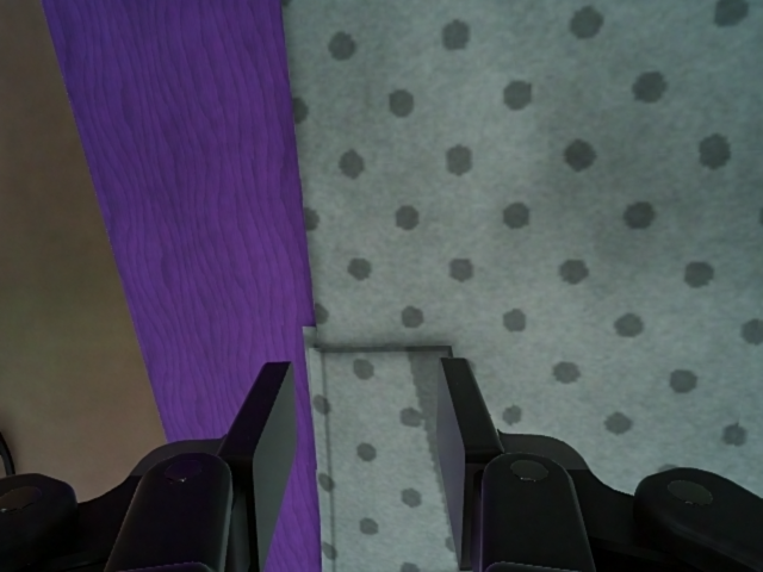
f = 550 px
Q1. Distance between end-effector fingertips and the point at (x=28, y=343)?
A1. 333 millimeters.

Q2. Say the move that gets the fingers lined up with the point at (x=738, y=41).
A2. Right: 98 millimeters, then up: 81 millimeters.

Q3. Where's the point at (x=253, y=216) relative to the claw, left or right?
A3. Left.

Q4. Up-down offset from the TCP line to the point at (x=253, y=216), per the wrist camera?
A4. Up: 28 millimeters.

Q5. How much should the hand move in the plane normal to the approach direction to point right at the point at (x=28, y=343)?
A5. Left: 228 millimeters, then down: 74 millimeters.

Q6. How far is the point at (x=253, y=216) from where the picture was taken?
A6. 206 millimeters.

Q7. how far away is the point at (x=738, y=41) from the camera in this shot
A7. 148 millimeters.

